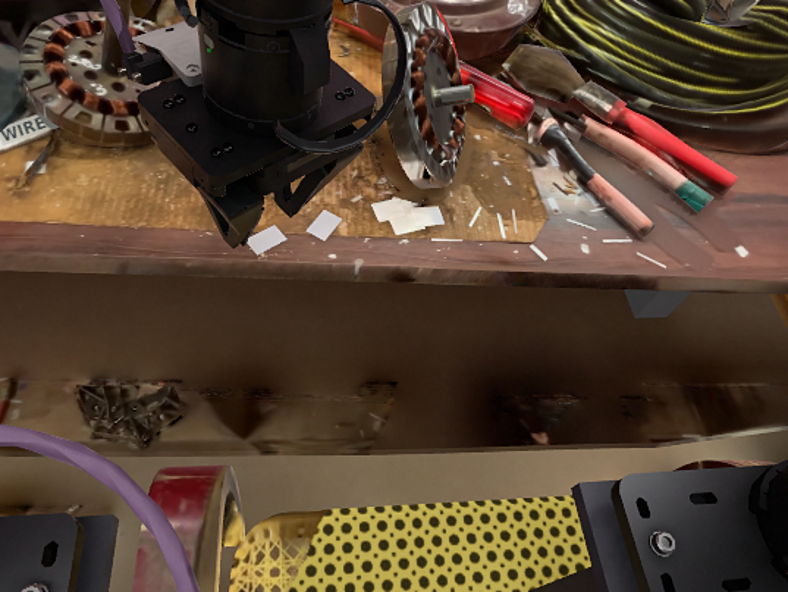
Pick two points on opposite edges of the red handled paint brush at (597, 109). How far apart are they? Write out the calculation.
True size: about 21.5 cm
Opposite edges: (513, 50), (712, 190)
Size in the image = sqrt((712 - 513)^2 + (190 - 50)^2) = 243 px
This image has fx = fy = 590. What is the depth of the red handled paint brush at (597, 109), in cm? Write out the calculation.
Distance = focal length * true size / size in the image = 590 * 21.5 / 243 = 52.2 cm
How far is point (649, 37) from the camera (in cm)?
52.5
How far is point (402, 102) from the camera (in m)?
0.393
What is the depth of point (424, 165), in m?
0.419
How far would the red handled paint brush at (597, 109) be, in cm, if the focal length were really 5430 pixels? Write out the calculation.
Distance = focal length * true size / size in the image = 5430 * 21.5 / 243 = 480.4 cm
